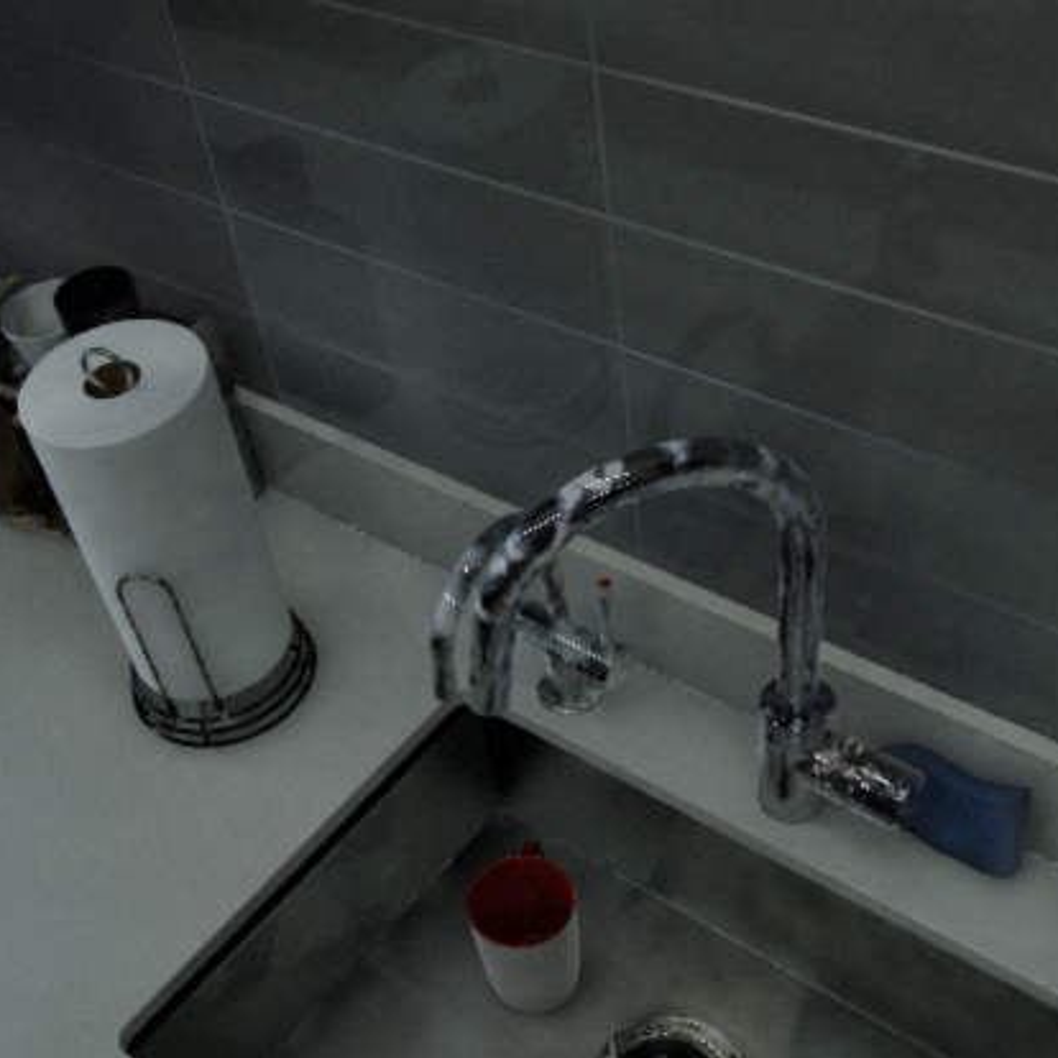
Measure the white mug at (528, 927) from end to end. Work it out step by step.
Actual size ≈ 13.3 cm
Edges: (505, 858), (554, 1006)
Size in pixels = √((554 - 505)² + (1006 - 858)²) = 156 px
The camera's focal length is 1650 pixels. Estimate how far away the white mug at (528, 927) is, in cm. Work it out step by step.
Distance = focal length × actual size / size in pixels = 1650 × 13.3 / 156 = 140.7 cm
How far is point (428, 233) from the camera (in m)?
1.186
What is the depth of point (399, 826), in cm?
138.2
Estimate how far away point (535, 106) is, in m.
1.028
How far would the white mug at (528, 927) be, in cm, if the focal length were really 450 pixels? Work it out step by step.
Distance = focal length × actual size / size in pixels = 450 × 13.3 / 156 = 38.4 cm
